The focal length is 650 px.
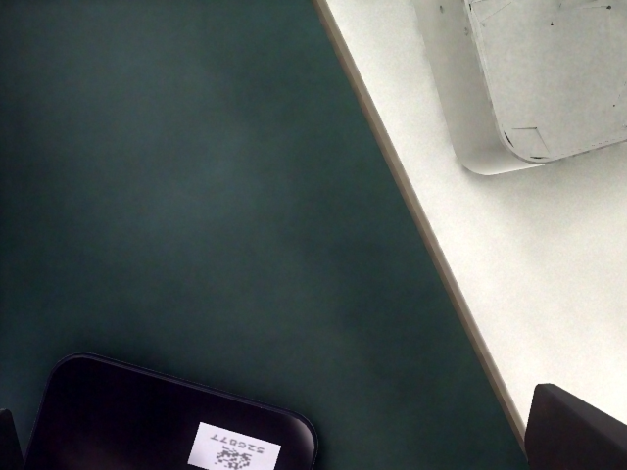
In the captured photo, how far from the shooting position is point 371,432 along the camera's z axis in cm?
18.8

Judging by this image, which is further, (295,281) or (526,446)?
(295,281)

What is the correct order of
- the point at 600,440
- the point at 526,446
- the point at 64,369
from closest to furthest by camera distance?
the point at 600,440 → the point at 526,446 → the point at 64,369

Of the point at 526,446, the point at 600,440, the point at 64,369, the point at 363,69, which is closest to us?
the point at 600,440

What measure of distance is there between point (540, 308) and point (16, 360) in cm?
89.0

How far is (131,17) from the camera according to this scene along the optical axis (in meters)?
0.18

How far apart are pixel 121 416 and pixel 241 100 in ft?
0.31

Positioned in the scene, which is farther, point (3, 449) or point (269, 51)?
point (269, 51)

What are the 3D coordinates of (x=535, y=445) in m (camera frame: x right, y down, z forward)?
(0.038, 0.036, 0.112)

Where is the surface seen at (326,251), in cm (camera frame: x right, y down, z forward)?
(0.4, 0.5, 18.6)

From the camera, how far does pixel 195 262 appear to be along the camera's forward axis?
7.27 inches

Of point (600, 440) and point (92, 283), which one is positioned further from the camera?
point (92, 283)

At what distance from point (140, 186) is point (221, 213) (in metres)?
0.02

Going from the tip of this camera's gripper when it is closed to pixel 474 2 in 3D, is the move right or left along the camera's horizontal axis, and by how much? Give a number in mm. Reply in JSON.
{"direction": "right", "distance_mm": 180}

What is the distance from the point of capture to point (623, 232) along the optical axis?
3.168ft

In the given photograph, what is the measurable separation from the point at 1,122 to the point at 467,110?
672mm

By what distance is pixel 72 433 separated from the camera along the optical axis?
176 millimetres

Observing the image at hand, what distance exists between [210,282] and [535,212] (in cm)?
85.4

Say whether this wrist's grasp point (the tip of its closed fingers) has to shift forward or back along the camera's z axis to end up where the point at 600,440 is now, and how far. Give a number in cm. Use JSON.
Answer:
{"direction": "back", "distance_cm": 2.4}

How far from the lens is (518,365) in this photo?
966mm

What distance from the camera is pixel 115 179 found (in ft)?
0.60

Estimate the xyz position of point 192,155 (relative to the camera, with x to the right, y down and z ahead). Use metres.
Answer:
(-0.034, -0.023, 0.184)

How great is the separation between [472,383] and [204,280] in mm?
83

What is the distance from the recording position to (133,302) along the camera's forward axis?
0.605 ft

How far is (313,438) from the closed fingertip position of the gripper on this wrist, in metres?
0.07

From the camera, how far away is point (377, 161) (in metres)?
0.19

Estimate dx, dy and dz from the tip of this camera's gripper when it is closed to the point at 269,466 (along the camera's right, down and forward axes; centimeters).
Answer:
(-0.5, 3.1, 6.5)
